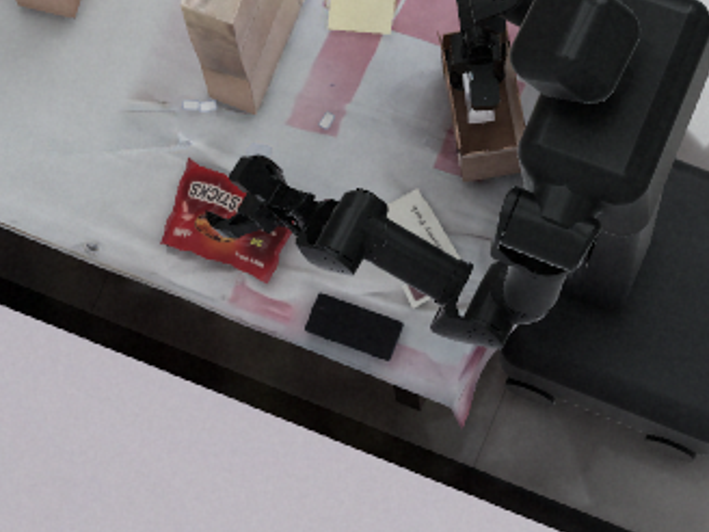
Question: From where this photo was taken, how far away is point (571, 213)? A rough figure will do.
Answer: 3.4 m

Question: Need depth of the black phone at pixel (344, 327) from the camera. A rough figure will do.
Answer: 4.0 m

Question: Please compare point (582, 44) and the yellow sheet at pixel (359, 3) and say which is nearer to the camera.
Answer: point (582, 44)

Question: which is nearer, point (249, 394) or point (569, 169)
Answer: point (569, 169)

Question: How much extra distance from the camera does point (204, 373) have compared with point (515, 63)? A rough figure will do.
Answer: 1.2 m

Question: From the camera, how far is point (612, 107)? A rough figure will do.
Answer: 3.4 m

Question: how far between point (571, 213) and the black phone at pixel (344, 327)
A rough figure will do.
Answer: 0.8 m

